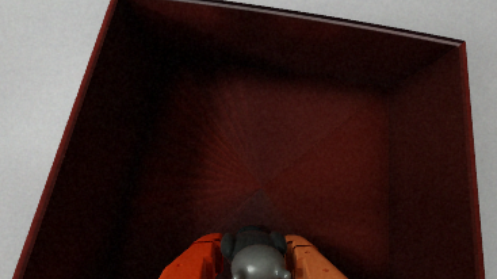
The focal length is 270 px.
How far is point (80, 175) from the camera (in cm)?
8.3
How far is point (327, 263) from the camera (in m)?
0.079
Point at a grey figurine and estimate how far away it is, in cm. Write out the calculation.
Pixel: (260, 251)
Edges: (229, 262), (284, 255)
Span in the image = √((284 − 229)² + (262 − 255)²) = 55 px
True span ≈ 1.6 cm
Distance from the camera = focal length × true span / span in the image = 270 × 1.6 / 55 = 7.9 cm
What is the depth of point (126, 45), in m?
0.099
